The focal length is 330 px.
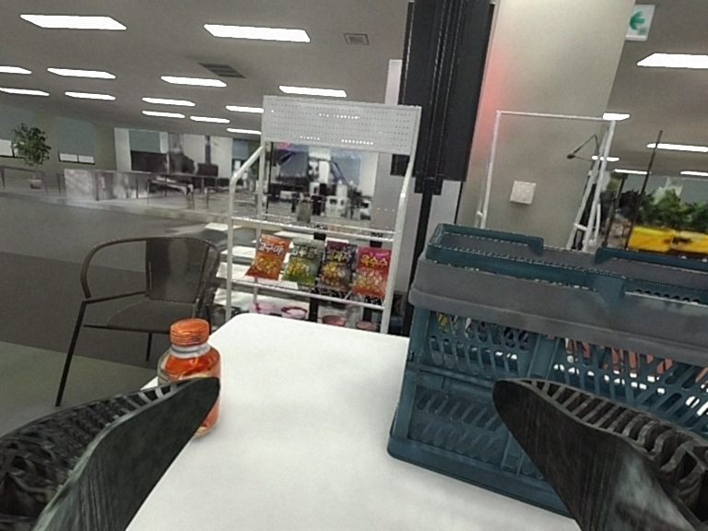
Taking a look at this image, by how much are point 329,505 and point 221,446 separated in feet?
0.46

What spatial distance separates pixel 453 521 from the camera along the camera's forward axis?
323 mm

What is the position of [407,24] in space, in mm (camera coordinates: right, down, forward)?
(224, -1018, 1395)

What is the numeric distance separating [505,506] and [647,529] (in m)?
0.36

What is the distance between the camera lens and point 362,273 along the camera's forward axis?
57.51 inches

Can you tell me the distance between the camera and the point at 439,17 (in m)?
1.29

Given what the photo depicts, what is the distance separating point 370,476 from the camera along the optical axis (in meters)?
0.36

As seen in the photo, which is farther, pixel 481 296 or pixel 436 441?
pixel 436 441

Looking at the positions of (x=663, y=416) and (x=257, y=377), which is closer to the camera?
(x=663, y=416)

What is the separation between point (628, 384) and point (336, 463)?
305mm

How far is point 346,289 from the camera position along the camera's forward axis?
1476 millimetres

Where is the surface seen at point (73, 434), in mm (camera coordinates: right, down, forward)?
(-65, 39, 76)

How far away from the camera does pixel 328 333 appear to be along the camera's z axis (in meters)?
0.68

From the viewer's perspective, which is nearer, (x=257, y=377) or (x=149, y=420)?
(x=149, y=420)

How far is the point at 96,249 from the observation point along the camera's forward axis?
1.57m

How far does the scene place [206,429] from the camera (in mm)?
385

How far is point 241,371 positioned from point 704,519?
0.53 m
